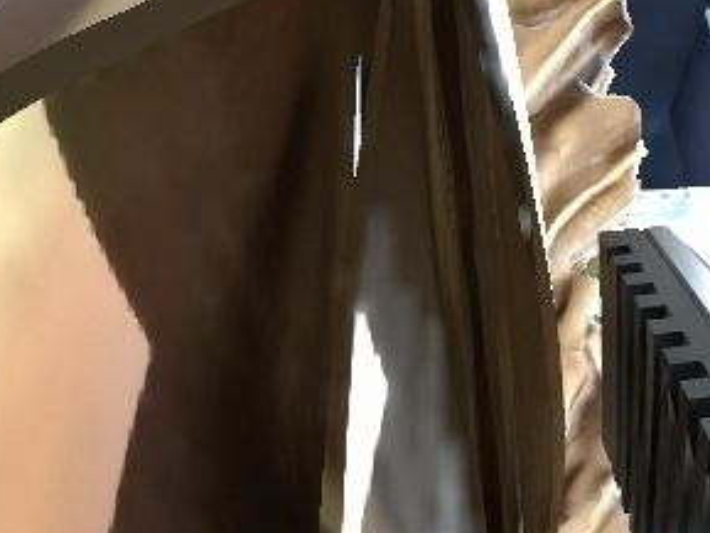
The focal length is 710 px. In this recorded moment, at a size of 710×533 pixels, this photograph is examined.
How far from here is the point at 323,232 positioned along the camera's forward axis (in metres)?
0.08

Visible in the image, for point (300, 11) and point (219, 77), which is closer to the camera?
point (219, 77)

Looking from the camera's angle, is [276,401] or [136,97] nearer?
[136,97]

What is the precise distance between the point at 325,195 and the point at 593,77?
1.906 feet

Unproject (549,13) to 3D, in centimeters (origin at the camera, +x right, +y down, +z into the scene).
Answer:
(17.2, -23.3, 59.8)

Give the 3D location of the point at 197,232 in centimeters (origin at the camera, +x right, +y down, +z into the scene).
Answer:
(-0.9, -0.2, 4.0)

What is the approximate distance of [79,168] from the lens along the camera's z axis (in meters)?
0.03

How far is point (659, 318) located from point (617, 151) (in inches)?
22.48

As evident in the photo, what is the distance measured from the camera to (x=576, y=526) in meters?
0.48

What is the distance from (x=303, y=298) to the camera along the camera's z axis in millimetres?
65

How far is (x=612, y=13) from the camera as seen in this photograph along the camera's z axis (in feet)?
1.86

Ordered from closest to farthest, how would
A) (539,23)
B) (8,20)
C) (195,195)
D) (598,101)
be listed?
1. (8,20)
2. (195,195)
3. (598,101)
4. (539,23)

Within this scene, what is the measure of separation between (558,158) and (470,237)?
0.619 feet

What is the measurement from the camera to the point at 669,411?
0.135 feet

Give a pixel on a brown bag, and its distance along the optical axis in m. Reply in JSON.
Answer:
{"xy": [160, 519], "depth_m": 0.032}

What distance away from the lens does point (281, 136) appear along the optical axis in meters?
0.06

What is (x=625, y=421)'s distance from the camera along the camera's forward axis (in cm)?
5.6

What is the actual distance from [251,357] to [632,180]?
1.844 feet
